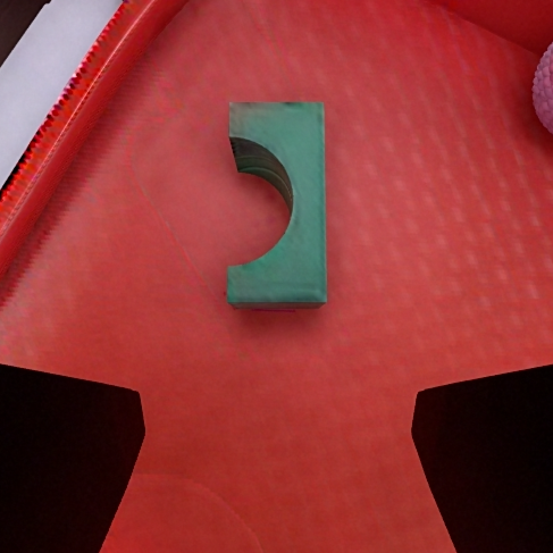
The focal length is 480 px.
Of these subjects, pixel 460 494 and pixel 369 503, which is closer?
pixel 460 494

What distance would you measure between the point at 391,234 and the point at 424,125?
4.2cm

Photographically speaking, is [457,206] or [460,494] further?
[457,206]

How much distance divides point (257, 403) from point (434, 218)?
0.088 meters

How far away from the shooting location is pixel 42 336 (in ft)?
0.528

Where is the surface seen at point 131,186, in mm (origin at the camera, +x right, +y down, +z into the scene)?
(-51, -31, 167)

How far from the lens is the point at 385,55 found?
17.3 cm

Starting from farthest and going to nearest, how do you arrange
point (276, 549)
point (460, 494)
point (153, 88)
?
1. point (153, 88)
2. point (276, 549)
3. point (460, 494)

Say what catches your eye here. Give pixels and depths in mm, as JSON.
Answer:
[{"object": "green block", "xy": [291, 164], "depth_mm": 137}]

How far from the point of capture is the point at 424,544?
151 millimetres

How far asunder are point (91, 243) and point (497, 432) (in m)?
0.142

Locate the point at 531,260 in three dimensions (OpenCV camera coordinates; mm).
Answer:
(88, -5, 163)

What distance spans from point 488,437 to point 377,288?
9.7 cm

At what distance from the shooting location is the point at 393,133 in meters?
0.169

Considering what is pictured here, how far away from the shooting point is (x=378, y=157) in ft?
0.551

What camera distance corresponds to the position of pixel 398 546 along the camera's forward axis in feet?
0.496

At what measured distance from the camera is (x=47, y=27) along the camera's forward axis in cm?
18.3

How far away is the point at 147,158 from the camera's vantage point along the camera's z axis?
169 millimetres
